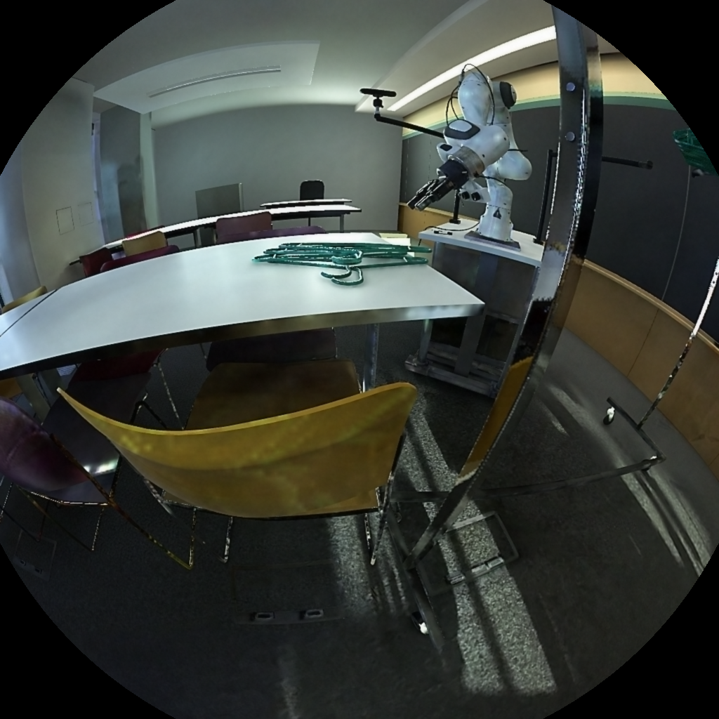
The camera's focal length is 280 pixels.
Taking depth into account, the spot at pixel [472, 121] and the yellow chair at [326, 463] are 997 mm apart.
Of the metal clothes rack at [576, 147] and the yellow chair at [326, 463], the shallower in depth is the metal clothes rack.
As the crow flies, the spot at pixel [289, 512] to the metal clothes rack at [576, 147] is 513 mm.
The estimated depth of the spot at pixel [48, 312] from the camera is 482 mm.
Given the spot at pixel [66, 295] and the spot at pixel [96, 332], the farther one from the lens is the spot at pixel [66, 295].
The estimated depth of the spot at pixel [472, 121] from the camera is 594 mm.
